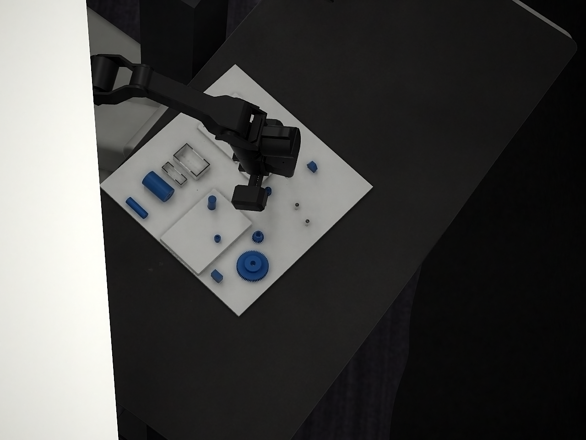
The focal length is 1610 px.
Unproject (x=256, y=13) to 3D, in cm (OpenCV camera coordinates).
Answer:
(-7.6, -42.8, 335.0)

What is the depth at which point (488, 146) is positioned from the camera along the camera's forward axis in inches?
128.85

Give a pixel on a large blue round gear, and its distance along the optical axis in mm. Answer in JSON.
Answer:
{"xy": [251, 271], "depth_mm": 3104}

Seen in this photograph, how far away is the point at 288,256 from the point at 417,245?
258mm

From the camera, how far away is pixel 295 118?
3265 millimetres

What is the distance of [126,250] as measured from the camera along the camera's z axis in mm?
3129

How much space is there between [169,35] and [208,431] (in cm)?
95.5

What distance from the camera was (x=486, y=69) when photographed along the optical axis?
10.958ft

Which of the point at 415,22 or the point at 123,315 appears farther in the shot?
the point at 415,22

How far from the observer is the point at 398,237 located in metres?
3.183

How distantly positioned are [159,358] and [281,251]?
0.319m

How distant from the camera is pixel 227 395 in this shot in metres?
3.034

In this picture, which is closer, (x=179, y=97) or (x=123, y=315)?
(x=179, y=97)

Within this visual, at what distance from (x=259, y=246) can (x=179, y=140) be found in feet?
0.904

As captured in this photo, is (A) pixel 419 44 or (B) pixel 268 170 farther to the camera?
(A) pixel 419 44

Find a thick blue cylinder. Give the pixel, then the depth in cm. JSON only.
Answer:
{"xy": [151, 180], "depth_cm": 314.7}

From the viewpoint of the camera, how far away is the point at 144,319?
3.079 m

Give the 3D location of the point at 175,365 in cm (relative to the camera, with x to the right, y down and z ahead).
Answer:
(-22.3, 27.4, 304.9)

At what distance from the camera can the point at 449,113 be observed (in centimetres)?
329.5
